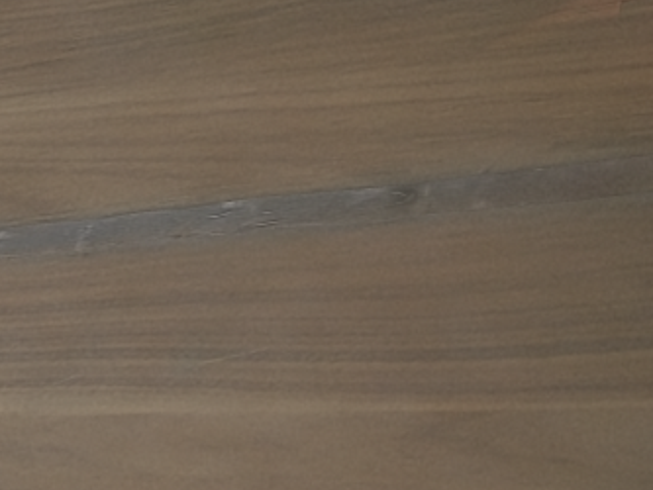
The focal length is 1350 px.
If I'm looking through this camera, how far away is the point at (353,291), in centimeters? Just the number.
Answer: 46.8
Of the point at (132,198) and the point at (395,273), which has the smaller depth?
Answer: point at (395,273)
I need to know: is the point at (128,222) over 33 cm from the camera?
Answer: yes
